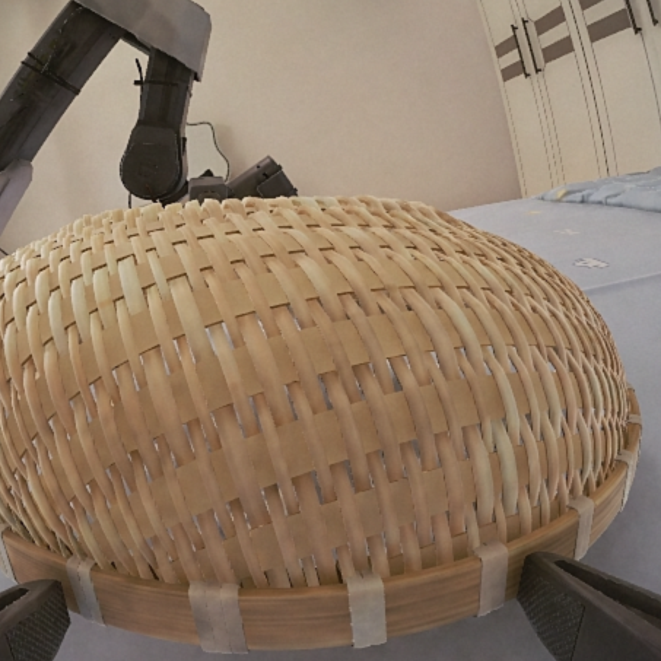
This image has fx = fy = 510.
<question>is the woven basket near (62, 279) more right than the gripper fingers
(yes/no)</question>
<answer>no</answer>
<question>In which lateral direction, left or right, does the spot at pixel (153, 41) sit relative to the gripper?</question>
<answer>Pretty sure it's left.</answer>
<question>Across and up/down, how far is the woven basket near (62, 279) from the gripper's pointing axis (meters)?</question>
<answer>Move 0.051 m left and 0.065 m up.</answer>
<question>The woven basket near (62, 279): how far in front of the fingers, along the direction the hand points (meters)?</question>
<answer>That'd be 0.017 m.</answer>
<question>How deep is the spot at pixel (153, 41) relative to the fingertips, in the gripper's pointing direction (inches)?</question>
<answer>12.0 in.</answer>
